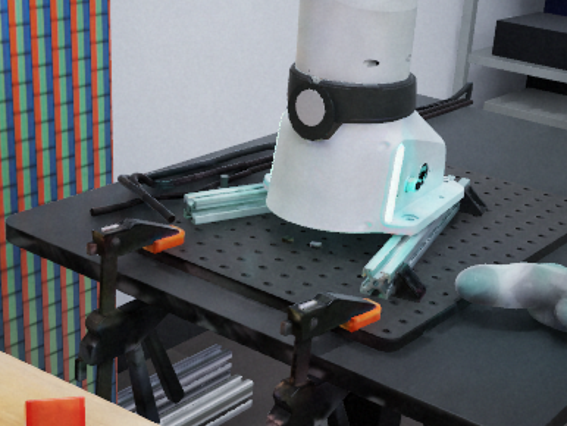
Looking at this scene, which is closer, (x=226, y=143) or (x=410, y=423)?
(x=410, y=423)

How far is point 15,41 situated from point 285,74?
0.982m

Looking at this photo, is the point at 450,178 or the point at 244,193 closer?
the point at 244,193

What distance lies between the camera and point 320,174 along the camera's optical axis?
3.311 ft

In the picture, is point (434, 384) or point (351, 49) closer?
point (434, 384)

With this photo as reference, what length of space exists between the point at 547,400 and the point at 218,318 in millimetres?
282

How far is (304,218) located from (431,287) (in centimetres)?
13.6

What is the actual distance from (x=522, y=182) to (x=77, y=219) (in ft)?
1.823

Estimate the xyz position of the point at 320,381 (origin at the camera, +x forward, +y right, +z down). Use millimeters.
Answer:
(889, 31, 140)

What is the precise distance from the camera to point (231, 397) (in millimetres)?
2120

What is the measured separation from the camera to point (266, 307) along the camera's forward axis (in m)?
0.943

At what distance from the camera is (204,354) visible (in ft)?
7.084

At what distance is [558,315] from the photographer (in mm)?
912

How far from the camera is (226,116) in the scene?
7.729 ft

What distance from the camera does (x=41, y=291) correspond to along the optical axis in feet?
5.741

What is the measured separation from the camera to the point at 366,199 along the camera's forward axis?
1.010 metres

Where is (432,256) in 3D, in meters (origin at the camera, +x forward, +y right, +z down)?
(1.049, 0.146, 0.042)
